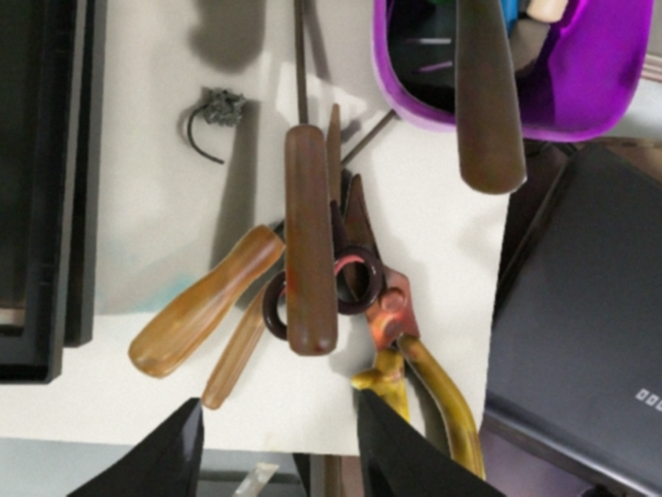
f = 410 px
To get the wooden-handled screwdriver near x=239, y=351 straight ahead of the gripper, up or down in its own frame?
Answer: Down.
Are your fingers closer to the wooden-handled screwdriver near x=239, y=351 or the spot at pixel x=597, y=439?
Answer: The wooden-handled screwdriver near x=239, y=351.
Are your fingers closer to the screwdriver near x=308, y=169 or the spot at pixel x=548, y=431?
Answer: The screwdriver near x=308, y=169.
